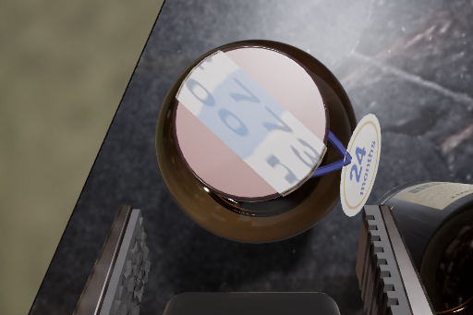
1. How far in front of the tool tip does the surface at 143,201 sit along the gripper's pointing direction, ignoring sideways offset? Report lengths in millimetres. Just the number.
185
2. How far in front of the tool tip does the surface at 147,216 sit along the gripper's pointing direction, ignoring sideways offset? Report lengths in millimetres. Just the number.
179
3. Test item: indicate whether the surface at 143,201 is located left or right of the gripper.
left
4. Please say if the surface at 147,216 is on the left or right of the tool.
left
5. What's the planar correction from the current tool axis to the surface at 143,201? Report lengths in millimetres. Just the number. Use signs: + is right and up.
[-81, -136]
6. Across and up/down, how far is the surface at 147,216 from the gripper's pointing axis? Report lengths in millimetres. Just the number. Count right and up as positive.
[-78, -144]
